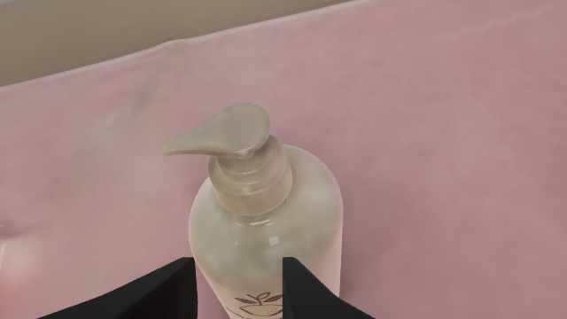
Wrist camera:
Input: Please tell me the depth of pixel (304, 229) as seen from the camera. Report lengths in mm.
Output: 200 mm
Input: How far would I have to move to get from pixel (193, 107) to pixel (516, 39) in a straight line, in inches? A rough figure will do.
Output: 11 in
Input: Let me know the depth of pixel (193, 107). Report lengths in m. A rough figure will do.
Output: 0.42 m
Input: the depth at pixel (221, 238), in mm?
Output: 199 mm
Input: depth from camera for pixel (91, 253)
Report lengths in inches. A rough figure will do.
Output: 13 in
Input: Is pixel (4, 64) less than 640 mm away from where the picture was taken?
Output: yep
